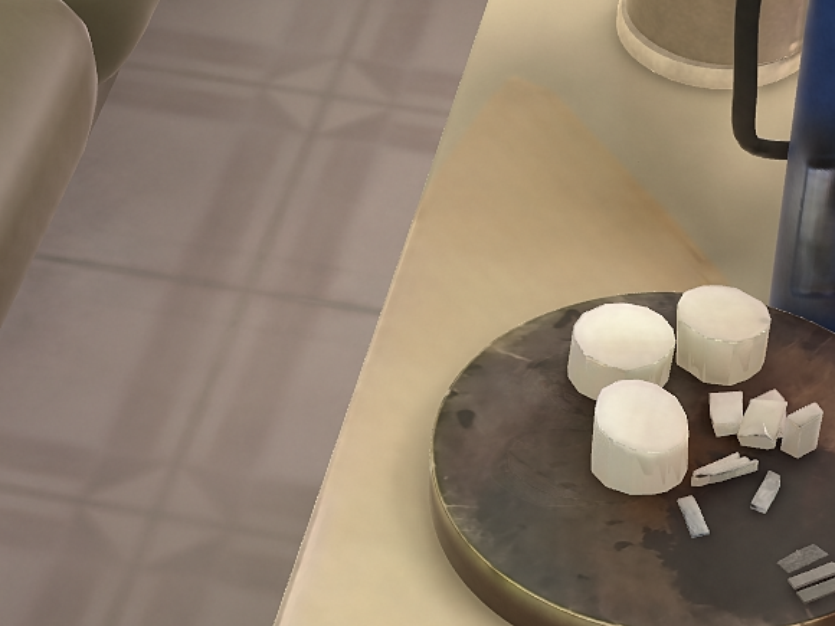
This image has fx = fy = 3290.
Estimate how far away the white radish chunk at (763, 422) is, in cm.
210.2
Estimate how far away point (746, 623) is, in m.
1.950
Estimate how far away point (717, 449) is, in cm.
206.5
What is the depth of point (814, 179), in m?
2.099
